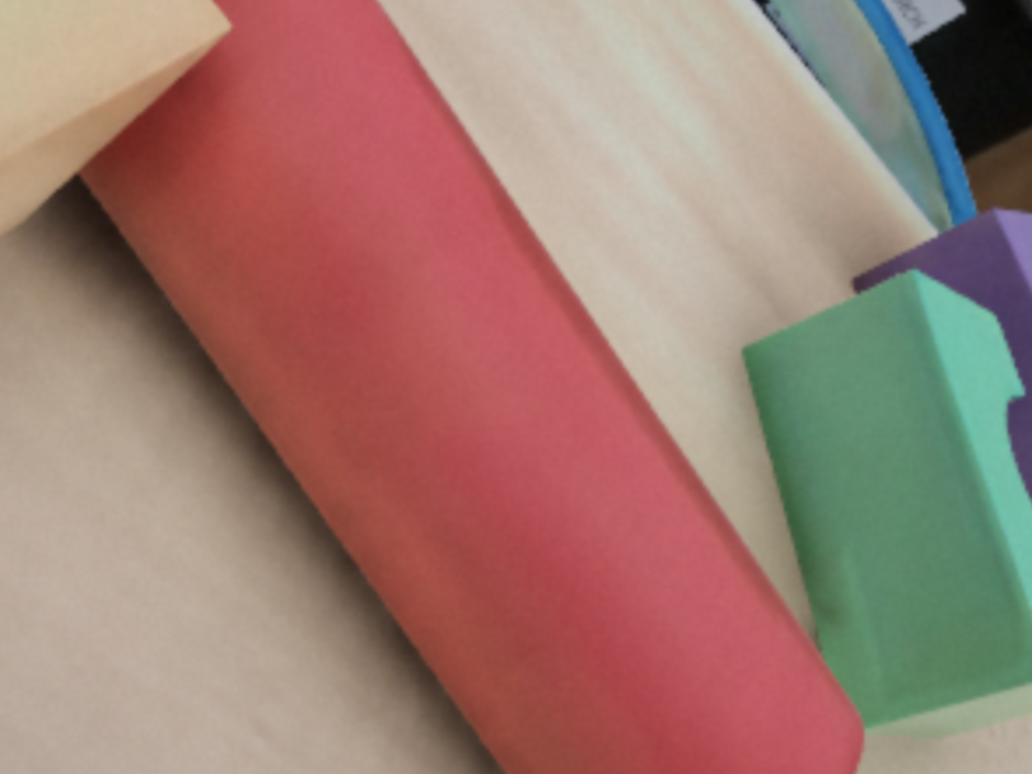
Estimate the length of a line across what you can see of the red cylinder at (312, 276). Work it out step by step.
Real size ≈ 3.7 cm
Endpoints: (206, 349), (486, 158)
Size in pixels = sqrt((486 - 206)^2 + (349 - 158)^2) = 339 px
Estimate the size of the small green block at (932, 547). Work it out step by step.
Real size ≈ 8.0 cm
Endpoints: (840, 301), (998, 724)
Size in pixels = sqrt((998 - 840)^2 + (724 - 301)^2) = 452 px
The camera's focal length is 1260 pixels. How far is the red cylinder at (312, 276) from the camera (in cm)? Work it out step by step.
Distance = focal length * real size / size in pixels = 1260 * 3.7 / 339 = 13.8 cm
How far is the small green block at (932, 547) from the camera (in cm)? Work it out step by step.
Distance = focal length * real size / size in pixels = 1260 * 8.0 / 452 = 22.3 cm
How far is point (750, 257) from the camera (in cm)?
27.5
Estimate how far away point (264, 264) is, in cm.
12.8
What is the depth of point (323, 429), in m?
0.132
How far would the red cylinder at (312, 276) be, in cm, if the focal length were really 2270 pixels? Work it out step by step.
Distance = focal length * real size / size in pixels = 2270 * 3.7 / 339 = 24.8 cm
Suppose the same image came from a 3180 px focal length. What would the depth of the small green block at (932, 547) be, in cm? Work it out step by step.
Distance = focal length * real size / size in pixels = 3180 * 8.0 / 452 = 56.3 cm
